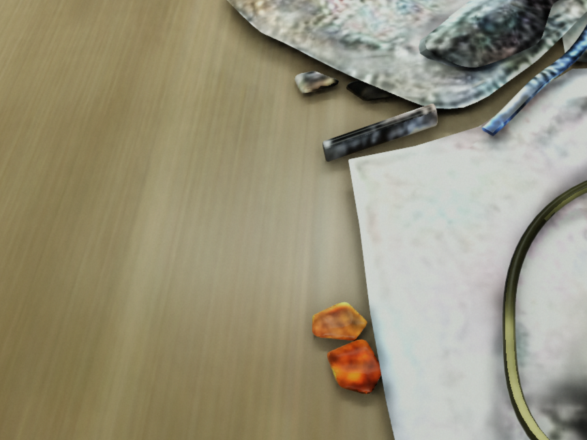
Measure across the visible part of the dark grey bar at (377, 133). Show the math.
Physical size ~ 6.0 cm
Opposite edges: (323, 152), (436, 113)
Size in the image = sqrt((436 - 323)**2 + (152 - 113)**2) = 120 px
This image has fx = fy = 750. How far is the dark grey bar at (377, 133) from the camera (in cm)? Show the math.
Distance from the camera = focal length * physical size / size in the image = 750 * 6.0 / 120 = 37.5 cm
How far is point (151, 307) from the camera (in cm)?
34.5
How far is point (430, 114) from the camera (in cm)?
37.2
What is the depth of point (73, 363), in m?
0.34
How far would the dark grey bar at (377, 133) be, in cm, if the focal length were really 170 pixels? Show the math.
Distance from the camera = focal length * physical size / size in the image = 170 * 6.0 / 120 = 8.5 cm
